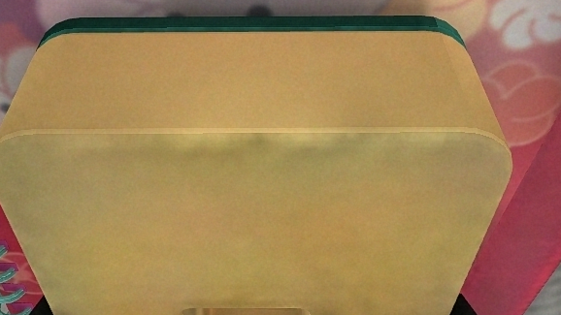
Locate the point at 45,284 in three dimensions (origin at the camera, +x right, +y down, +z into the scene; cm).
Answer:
(-3.8, 2.1, 9.5)

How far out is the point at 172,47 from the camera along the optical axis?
0.284 ft

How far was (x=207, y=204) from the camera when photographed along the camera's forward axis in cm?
8.2

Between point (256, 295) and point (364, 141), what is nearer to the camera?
point (364, 141)

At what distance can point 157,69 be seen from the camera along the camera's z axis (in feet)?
0.271

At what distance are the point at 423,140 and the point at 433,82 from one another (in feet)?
0.036

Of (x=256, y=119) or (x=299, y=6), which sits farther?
(x=299, y=6)

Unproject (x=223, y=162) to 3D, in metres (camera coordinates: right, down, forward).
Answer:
(-0.007, 0.001, 0.076)

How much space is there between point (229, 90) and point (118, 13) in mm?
44

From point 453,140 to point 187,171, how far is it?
0.034m

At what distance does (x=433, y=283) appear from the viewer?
0.317 ft

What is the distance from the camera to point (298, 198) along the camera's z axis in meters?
0.081

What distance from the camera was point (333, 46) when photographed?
87 millimetres

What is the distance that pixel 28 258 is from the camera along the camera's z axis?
0.295 ft

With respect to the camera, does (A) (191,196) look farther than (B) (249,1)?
No

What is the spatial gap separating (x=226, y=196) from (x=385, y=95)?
0.083 feet

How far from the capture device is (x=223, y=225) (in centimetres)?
8.5
